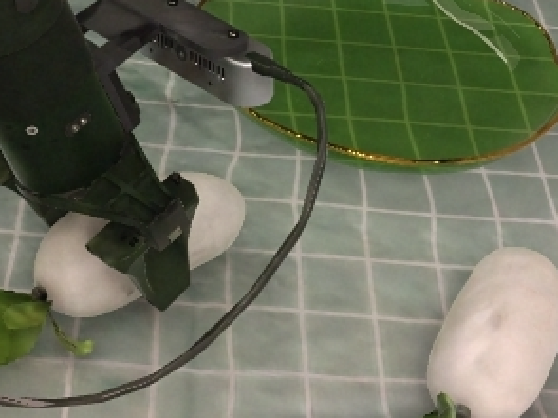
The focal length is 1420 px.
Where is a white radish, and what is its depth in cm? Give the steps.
Pixel: (464, 375)
Edge pixels: (434, 343), (540, 388)
Size in the image = √((540 - 434)² + (388 - 343)²) = 115 px
Actual size ≈ 5.4 cm
Distance = focal length × actual size / size in the image = 1420 × 5.4 / 115 = 66.7 cm
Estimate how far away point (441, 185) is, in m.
0.866
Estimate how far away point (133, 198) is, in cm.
65.3
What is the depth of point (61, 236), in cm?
71.5
